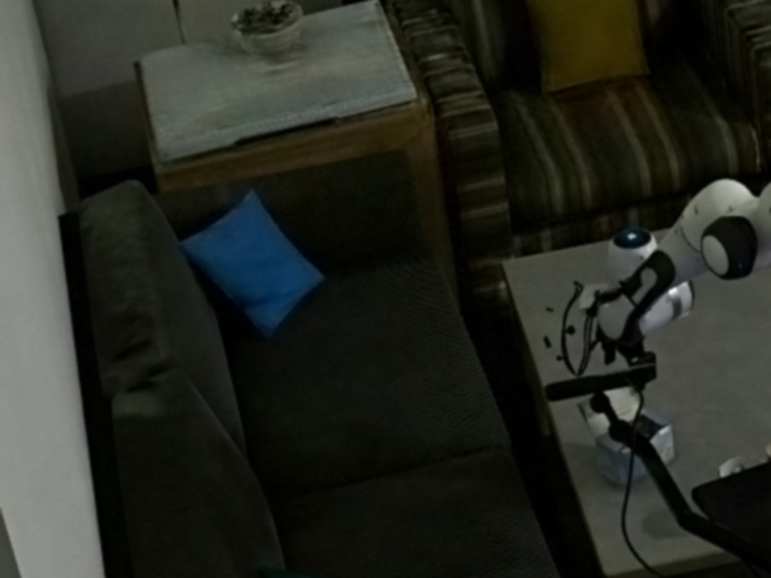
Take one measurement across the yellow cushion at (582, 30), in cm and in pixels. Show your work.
True span ≈ 24.4 cm
Opposite edges: (536, 38), (636, 21)
Span in pixels = √((636 − 536)² + (38 − 21)²) = 101 px
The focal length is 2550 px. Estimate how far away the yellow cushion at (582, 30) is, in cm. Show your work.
Depth = focal length × true span / span in pixels = 2550 × 24.4 / 101 = 616.0 cm
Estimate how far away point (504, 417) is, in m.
5.744
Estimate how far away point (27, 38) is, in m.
5.715
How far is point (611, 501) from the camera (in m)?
4.711
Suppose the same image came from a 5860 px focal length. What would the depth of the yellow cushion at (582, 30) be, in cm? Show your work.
Depth = focal length × true span / span in pixels = 5860 × 24.4 / 101 = 1415.7 cm
